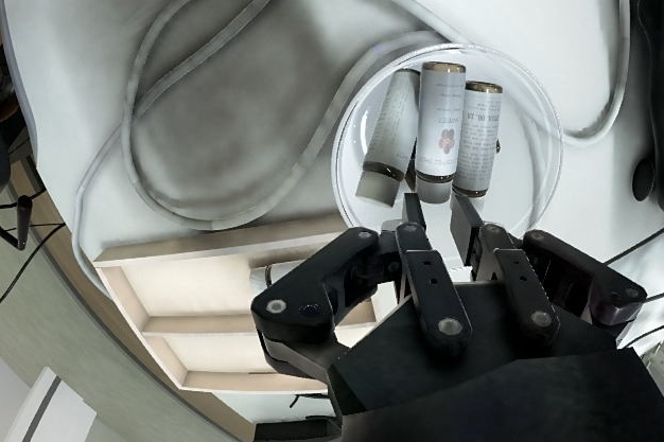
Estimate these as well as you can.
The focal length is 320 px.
Prompt: How wide is the small bottle at x=440, y=85, for grasping purposes (inches)? No need to be exact. Just the number.
Response: 1

Prompt: Say how far the light grey cable at x=224, y=38 is from the small bottle at x=440, y=85. (in inches) No need to be exact. Just the number.
Response: 5

